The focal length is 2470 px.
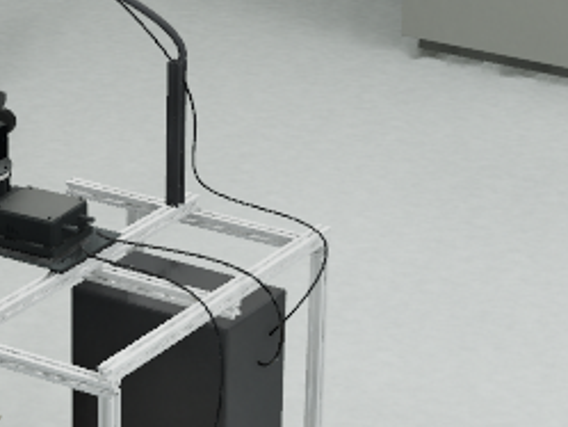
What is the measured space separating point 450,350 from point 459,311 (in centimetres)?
16.8

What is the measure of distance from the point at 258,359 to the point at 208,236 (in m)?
1.439

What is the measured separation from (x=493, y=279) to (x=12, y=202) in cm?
157.2

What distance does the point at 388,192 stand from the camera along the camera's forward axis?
197.27 inches

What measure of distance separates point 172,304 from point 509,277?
1.437 meters

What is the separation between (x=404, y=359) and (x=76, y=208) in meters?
1.183

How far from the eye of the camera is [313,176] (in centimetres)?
508.1

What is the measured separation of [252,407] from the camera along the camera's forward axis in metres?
3.355

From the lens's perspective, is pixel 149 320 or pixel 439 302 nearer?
pixel 149 320

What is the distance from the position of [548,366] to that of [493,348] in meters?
0.111

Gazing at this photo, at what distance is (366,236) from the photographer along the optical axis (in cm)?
479.4

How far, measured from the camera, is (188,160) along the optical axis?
202.54 inches

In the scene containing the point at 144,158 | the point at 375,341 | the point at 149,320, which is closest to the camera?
the point at 149,320

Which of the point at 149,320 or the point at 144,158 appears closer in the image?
the point at 149,320

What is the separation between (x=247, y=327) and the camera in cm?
329.4

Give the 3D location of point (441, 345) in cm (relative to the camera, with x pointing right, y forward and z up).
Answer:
(27.5, 434.0, -23.1)

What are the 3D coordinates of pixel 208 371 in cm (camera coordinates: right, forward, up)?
(-10.0, 328.2, -20.9)

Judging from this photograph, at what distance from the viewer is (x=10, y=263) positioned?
4.615 m

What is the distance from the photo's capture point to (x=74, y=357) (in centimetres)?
339.4

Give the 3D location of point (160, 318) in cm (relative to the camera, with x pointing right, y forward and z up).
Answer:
(-16.4, 329.6, -14.0)

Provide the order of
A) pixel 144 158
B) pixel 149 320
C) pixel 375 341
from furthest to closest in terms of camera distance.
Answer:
pixel 144 158, pixel 375 341, pixel 149 320

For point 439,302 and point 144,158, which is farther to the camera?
point 144,158

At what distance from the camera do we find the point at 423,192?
501.7 centimetres
